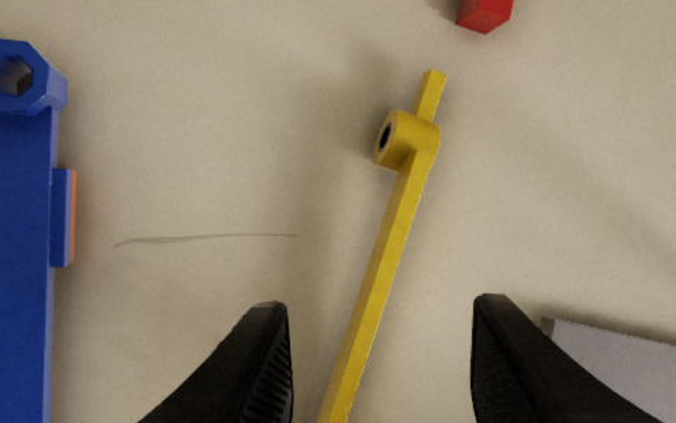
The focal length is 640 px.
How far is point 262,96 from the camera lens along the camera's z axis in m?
0.213

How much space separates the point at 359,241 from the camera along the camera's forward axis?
0.221 metres

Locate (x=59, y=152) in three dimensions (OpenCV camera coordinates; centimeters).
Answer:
(-8.6, -1.8, 19.8)

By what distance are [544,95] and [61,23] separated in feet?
0.550

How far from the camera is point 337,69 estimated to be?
0.220 metres

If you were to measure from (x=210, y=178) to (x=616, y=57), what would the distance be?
161 mm

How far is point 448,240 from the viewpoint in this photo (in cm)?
22.8

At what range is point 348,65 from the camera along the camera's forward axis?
22.1 cm

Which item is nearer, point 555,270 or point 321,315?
point 321,315

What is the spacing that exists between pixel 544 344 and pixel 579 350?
0.145 metres

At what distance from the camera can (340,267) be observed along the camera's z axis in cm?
21.9

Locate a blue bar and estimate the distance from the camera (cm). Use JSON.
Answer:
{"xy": [10, 182], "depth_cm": 17.7}

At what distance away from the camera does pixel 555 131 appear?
0.785ft

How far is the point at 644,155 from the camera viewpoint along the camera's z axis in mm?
248

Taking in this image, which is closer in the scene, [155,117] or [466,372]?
[155,117]

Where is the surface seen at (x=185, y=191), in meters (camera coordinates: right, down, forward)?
(-0.049, -0.007, 0.207)

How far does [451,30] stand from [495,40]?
0.057 feet
